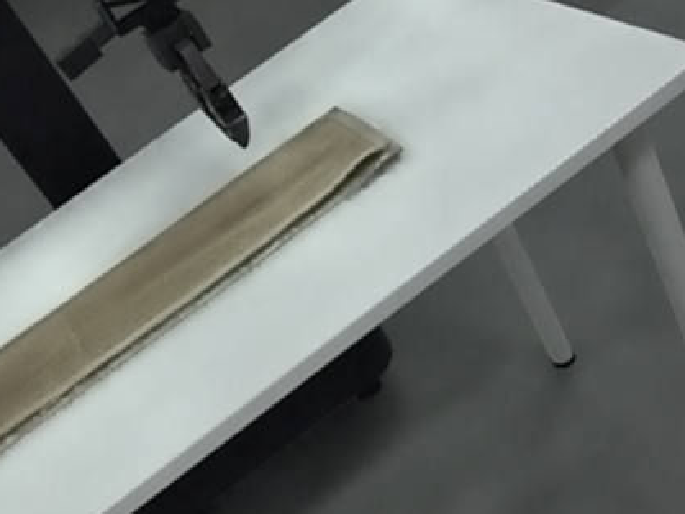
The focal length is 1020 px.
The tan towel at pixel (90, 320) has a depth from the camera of 1128 millimetres.
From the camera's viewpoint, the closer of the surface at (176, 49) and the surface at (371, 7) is the surface at (176, 49).
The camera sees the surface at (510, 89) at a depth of 1111 millimetres.
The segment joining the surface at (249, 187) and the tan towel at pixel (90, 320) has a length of 236 millimetres.
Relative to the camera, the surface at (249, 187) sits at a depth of 1186 millimetres.
